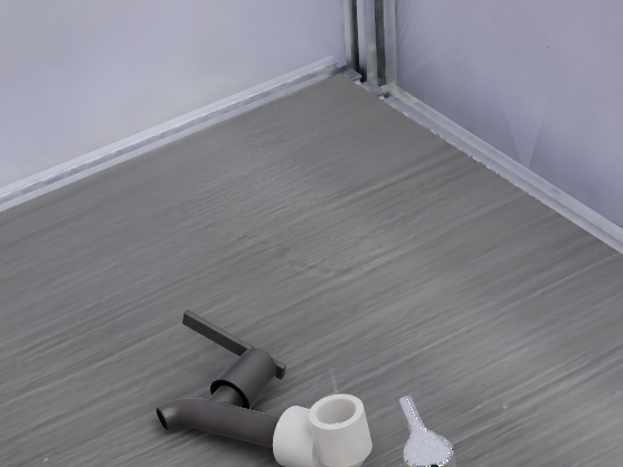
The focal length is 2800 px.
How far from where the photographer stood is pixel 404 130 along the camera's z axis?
6.731 feet

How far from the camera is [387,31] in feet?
7.061

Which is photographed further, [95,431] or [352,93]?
[352,93]

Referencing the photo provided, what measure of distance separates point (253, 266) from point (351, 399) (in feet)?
0.806

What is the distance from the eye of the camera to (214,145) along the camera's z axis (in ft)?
6.718

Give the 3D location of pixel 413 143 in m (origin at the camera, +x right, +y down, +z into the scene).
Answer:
(0.074, -0.065, 2.035)

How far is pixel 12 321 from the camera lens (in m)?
1.873

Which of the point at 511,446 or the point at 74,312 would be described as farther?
the point at 74,312

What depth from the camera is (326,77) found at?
2.136m

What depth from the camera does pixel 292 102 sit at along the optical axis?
6.870 ft

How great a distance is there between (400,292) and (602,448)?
0.707ft

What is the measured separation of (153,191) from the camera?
199.9 cm

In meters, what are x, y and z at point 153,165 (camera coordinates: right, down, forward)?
(-0.114, -0.049, 2.029)

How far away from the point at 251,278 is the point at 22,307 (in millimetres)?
155

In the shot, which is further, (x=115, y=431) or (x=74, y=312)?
(x=74, y=312)

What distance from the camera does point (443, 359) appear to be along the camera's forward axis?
5.939 ft

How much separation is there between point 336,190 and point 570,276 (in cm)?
19.8
